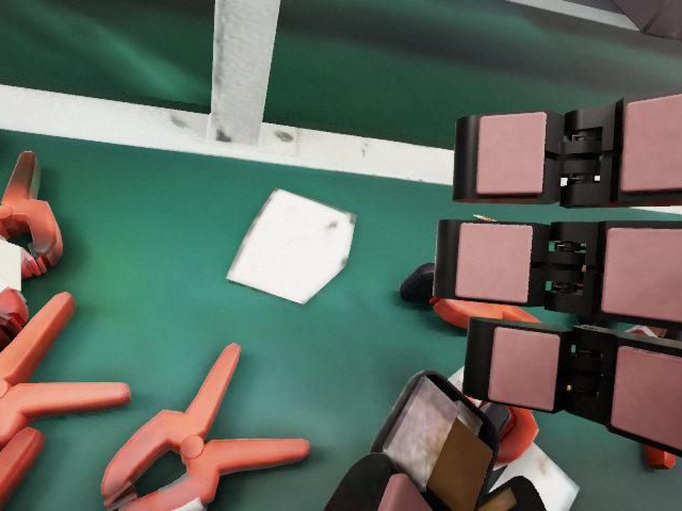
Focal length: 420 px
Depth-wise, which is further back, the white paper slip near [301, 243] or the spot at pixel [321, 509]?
the white paper slip near [301, 243]

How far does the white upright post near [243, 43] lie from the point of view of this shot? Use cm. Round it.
~25 cm

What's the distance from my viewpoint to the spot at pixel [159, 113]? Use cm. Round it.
~31 cm

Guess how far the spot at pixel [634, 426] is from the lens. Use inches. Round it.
~5 in

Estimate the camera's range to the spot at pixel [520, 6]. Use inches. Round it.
~24 in

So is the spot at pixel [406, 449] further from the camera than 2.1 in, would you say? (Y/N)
Y

